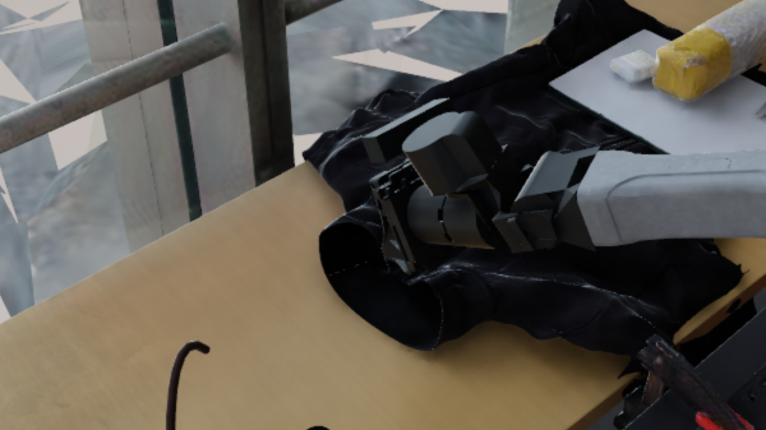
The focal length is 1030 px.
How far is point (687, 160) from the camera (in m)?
0.77
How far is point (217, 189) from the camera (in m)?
1.42
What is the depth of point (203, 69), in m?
1.29
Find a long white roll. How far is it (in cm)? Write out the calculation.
Pixel: (743, 22)
Opposite edges: (702, 24), (732, 77)
Size in the image = sqrt((732 - 702)^2 + (77 - 24)^2) = 61 px
Real size ≈ 7.7 cm
Distance = focal length * real size / size in the image = 1030 * 7.7 / 61 = 130.0 cm
